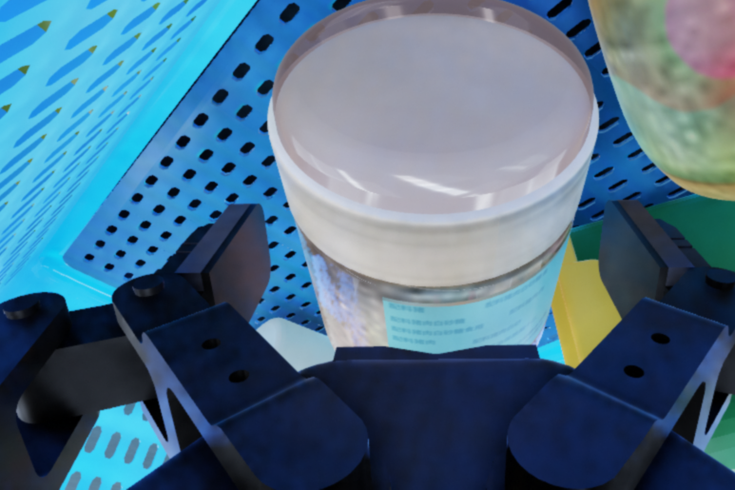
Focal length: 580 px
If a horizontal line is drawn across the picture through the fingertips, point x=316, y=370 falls below it.
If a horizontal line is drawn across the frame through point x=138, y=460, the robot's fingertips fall above it.
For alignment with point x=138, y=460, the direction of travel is left.
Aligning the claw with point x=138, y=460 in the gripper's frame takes 11.8 cm left and 11.9 cm down.
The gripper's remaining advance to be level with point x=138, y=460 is 3.5 cm.
